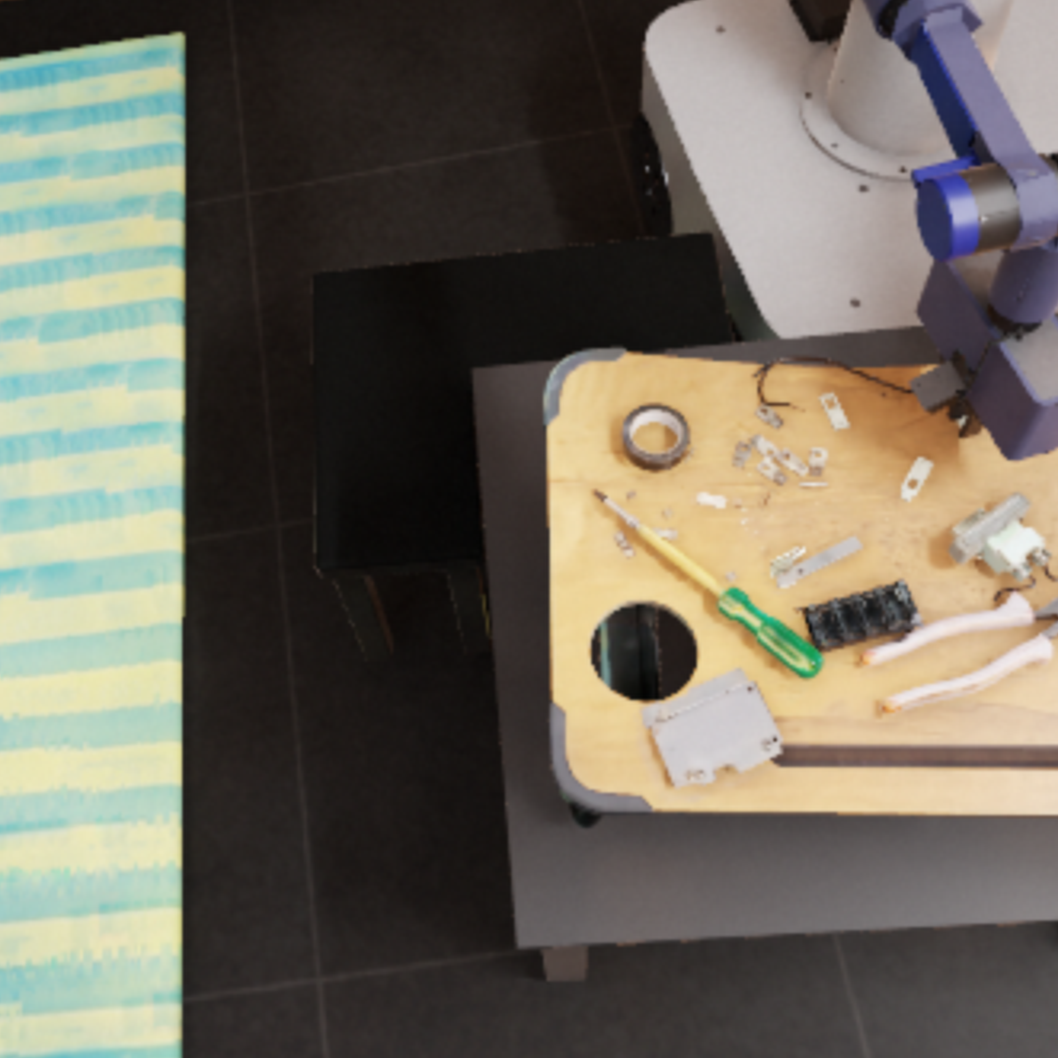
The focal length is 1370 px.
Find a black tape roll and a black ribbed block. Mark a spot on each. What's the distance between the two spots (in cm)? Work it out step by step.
Black tape roll: pixel (682, 429), depth ≈ 111.5 cm
Black ribbed block: pixel (826, 618), depth ≈ 103.9 cm
Difference across the image ≈ 16.9 cm
Depth difference = 111.5 − 103.9 = 7.6 cm
Straight-line distance = √(difference across the image² + depth difference²) = √(16.9² + 7.6²) = 18.5 cm
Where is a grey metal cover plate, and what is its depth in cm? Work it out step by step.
Pixel: (701, 739)
Opposite edges: (661, 753), (766, 708)
Span in the image = √((766 − 661)² + (753 − 708)²) = 114 px
Actual span ≈ 8.5 cm
Depth = focal length × actual span ÷ span in the image = 1370 × 8.5 ÷ 114 = 102.1 cm
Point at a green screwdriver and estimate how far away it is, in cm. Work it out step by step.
Pixel: (771, 640)
Opposite edges: (591, 490), (817, 671)
Span in the image = √((817 − 591)² + (671 − 490)²) = 290 px
Actual span ≈ 22.1 cm
Depth = focal length × actual span ÷ span in the image = 1370 × 22.1 ÷ 290 = 104.4 cm
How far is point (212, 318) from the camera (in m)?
2.114
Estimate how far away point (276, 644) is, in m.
1.838
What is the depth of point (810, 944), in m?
1.569
